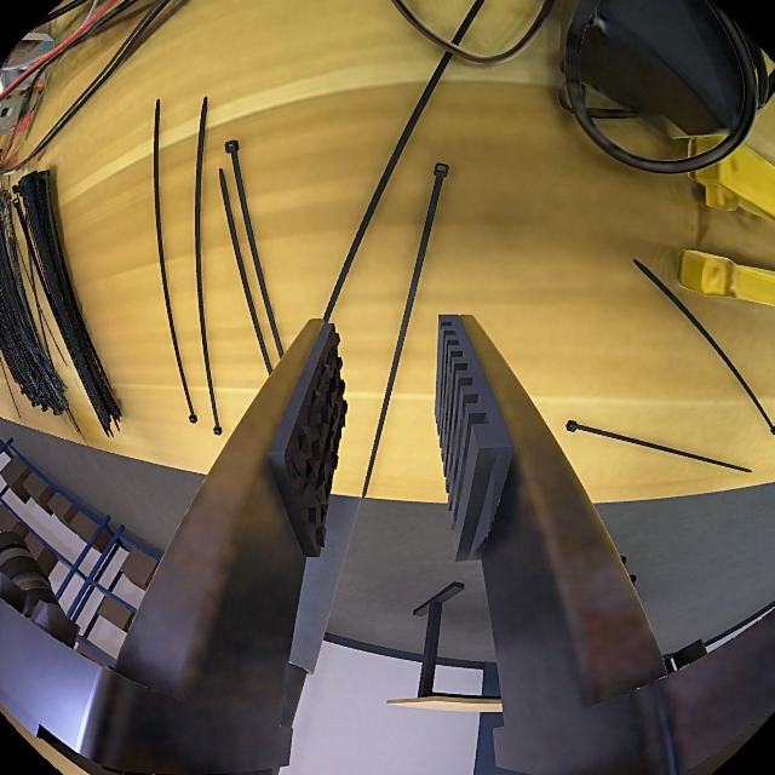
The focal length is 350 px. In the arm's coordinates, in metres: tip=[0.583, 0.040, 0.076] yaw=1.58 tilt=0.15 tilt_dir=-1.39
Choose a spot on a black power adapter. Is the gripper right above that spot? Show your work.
Black power adapter: at (623, 70)
Going straight down, the gripper lands at: (420, 271)
Gap right in the image ≈ 0.071 m
Gap up in the image ≈ 0.086 m
Image right, in the arm's axes = (cos(yaw), sin(yaw)) = (cos(1.58), sin(1.58)) = (-0.009, 1.000)
Image up, in the arm's axes = (-sin(yaw), cos(yaw)) = (-1.000, -0.009)
Move = gap right × image right + gap up × image up = 0.071 × (-0.009, 1.000) + 0.086 × (-1.000, -0.009) = (-0.087, 0.070) m
Goal = tip + move = (0.583, 0.040) + (-0.087, 0.070) = (0.496, 0.110) m
Distance to move = √((-0.087)² + 0.070²) = 0.112 m
Lined up (within 0.02 m)? 0.112 ≥ 0.02, so no
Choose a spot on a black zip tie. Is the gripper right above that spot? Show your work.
Black zip tie: at (394, 156)
Going straight down, the gripper lands at: (420, 271)
Gap right in the image ≈ -0.010 m
Gap up in the image ≈ 0.047 m
Image right, in the arm's axes = (cos(yaw), sin(yaw)) = (cos(1.58), sin(1.58)) = (-0.009, 1.000)
Image up, in the arm's axes = (-sin(yaw), cos(yaw)) = (-1.000, -0.009)
Move = gap right × image right + gap up × image up = -0.010 × (-0.009, 1.000) + 0.047 × (-1.000, -0.009) = (-0.047, -0.010) m
Goal = tip + move = (0.583, 0.040) + (-0.047, -0.010) = (0.536, 0.030) m
Distance to move = √((-0.047)² + (-0.010)²) = 0.048 m
Lined up (within 0.02 m)? 0.048 ≥ 0.02, so no
